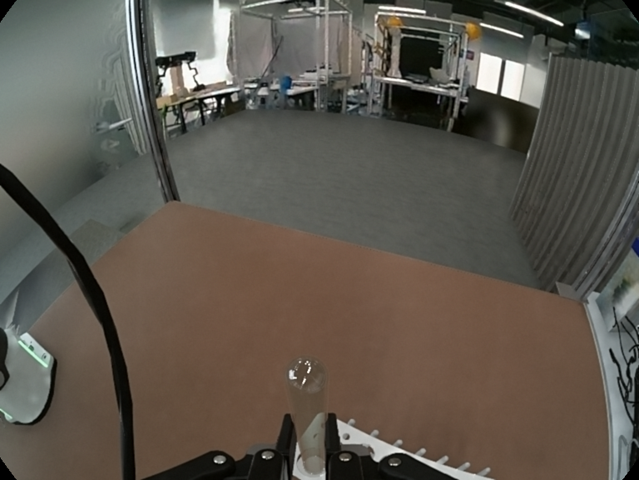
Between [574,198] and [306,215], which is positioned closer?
[574,198]

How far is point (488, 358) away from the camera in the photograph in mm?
342

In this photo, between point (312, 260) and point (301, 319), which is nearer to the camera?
point (301, 319)

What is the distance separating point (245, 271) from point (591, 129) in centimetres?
189.6

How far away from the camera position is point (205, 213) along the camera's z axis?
66.8 centimetres

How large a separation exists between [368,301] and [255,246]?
267 millimetres

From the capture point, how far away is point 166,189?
2.311 ft

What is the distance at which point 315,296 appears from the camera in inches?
18.06

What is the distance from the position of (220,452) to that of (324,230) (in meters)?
1.821

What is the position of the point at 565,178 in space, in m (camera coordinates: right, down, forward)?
(1.602, -0.399, 1.177)

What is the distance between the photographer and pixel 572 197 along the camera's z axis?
107.9 centimetres

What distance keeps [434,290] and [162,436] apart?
1.677ft

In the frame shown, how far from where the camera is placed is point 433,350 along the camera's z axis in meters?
0.366

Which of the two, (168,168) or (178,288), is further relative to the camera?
(168,168)

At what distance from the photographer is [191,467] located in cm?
6.4

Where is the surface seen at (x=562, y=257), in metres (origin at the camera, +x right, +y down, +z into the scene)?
(1.483, 0.109, 1.148)

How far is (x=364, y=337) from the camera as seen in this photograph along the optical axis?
39.2 centimetres

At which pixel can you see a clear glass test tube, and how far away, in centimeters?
(306, 393), 8.7 centimeters
